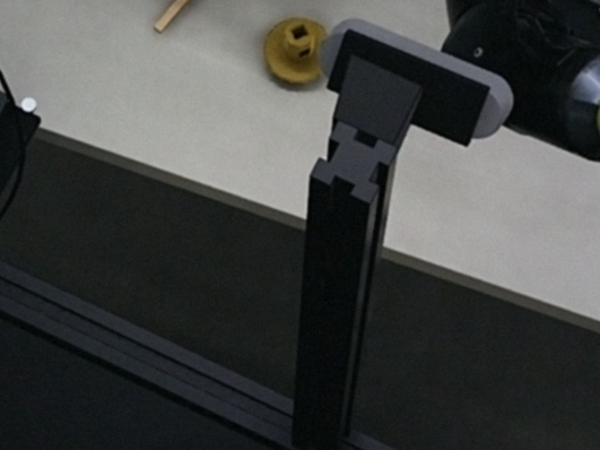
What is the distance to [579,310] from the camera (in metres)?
1.793

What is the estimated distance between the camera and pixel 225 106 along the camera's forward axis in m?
1.829

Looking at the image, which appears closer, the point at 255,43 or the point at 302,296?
the point at 302,296

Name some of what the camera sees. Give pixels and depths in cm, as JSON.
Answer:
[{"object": "wheel", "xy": [286, 41], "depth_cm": 180.2}]

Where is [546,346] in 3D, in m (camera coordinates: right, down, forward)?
(0.219, 0.108, 2.562)

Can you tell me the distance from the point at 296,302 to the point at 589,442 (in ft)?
0.944

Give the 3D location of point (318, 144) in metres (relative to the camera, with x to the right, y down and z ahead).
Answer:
(0.011, -0.051, 1.822)

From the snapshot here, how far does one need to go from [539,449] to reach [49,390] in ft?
2.793

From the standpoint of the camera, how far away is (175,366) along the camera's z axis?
1.789 m

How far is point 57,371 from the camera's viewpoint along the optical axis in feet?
5.825

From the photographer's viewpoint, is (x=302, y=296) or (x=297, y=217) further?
(x=297, y=217)

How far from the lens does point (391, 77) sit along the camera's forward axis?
128.5cm

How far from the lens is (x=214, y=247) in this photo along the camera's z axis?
258.4 centimetres

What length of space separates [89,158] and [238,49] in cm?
78.3

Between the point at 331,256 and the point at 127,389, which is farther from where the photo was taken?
the point at 127,389

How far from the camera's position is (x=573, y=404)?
2547 millimetres

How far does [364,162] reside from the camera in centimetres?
126.9

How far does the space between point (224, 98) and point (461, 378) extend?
0.778 metres
